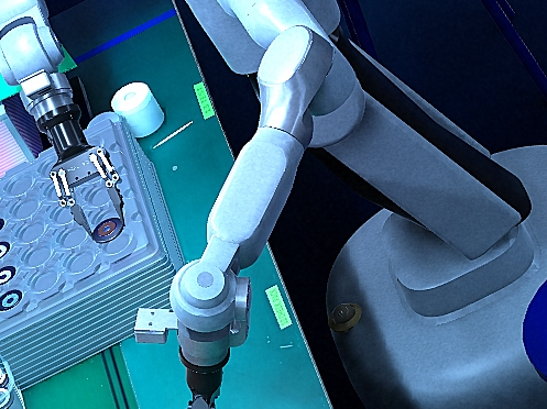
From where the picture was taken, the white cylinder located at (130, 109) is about four hundred seventy-five centimetres away.
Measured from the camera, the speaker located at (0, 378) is four hundred forty-four centimetres away.
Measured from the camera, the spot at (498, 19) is five hundred fifty-six centimetres away.
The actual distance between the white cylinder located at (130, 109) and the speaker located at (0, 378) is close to fifty-five centimetres.
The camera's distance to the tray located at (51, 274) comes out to four hundred forty-four centimetres.
